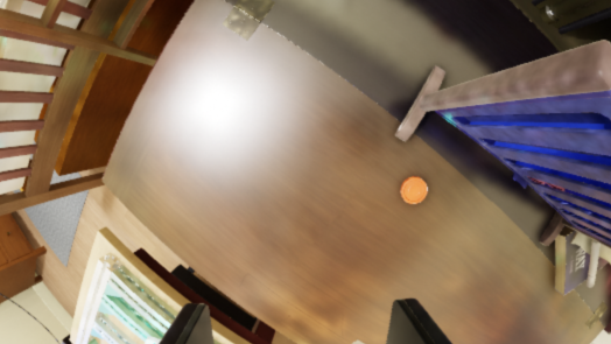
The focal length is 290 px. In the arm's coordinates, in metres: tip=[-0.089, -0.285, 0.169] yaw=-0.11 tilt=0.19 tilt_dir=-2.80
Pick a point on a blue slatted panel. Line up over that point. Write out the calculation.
Blue slatted panel: pixel (555, 117)
Spot straight below the gripper: (333, 172)
Gap right in the image ≈ 0.132 m
Gap up in the image ≈ 0.064 m
Image right, in the arm's axes = (cos(yaw), sin(yaw)) = (cos(-0.11), sin(-0.11)) = (0.994, -0.110)
Image up, in the arm's axes = (-sin(yaw), cos(yaw)) = (0.110, 0.994)
Move = gap right * image right + gap up * image up = 0.132 * (0.994, -0.110) + 0.064 * (0.110, 0.994) = (0.138, 0.049) m
New position = tip + move = (-0.089, -0.285) + (0.138, 0.049) = (0.049, -0.236) m
Length of the move = sqrt(0.138^2 + 0.049^2) = 0.146 m
Already lined up (within 0.02 m)? 0.146 >= 0.02, so no
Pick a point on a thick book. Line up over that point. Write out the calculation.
Thick book: pixel (566, 280)
Spot straight below the gripper: (333, 172)
Gap right in the image ≈ 0.353 m
Gap up in the image ≈ -0.152 m
Image right, in the arm's axes = (cos(yaw), sin(yaw)) = (cos(-0.11), sin(-0.11)) = (0.994, -0.110)
Image up, in the arm's axes = (-sin(yaw), cos(yaw)) = (0.110, 0.994)
Move = gap right * image right + gap up * image up = 0.353 * (0.994, -0.110) + (-0.152) * (0.110, 0.994) = (0.334, -0.190) m
New position = tip + move = (-0.089, -0.285) + (0.334, -0.190) = (0.245, -0.475) m
Length of the move = sqrt(0.334^2 + (-0.190)^2) = 0.384 m
Already lined up (within 0.02 m)? 0.384 >= 0.02, so no
